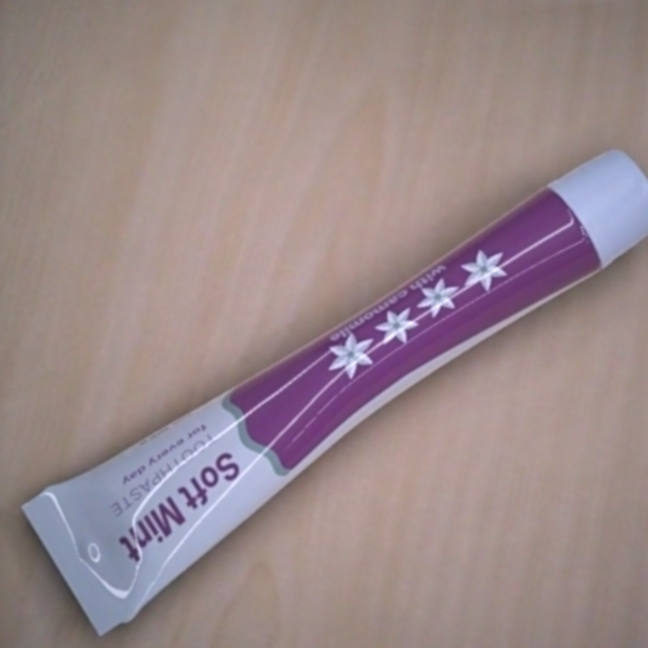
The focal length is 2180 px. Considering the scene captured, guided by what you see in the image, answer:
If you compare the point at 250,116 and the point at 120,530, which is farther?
the point at 250,116

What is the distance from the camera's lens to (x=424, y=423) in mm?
626

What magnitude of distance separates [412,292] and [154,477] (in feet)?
0.289

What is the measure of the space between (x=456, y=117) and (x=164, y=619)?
17.3 centimetres

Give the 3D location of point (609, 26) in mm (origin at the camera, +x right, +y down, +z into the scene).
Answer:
(87, -90, 662)

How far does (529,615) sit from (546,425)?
55mm

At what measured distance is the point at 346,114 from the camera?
2.154 ft

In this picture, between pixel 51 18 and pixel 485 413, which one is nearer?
pixel 485 413

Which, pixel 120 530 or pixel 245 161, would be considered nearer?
pixel 120 530

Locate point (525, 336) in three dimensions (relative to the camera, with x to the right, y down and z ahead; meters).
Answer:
(0.059, 0.004, 0.633)

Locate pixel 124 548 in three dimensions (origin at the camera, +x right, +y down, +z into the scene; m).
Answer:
(-0.055, 0.062, 0.602)

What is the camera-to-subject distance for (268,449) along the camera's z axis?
0.599 metres

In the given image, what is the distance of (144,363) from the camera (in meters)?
0.635

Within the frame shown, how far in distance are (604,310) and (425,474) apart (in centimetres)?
7.2

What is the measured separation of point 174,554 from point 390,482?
6.6 cm

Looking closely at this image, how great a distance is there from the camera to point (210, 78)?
662mm

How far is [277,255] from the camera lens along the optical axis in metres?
0.643

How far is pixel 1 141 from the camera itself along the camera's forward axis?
0.658 metres

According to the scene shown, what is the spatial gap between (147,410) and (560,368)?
4.73 inches

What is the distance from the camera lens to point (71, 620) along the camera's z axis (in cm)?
61.2

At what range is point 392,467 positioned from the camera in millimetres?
622
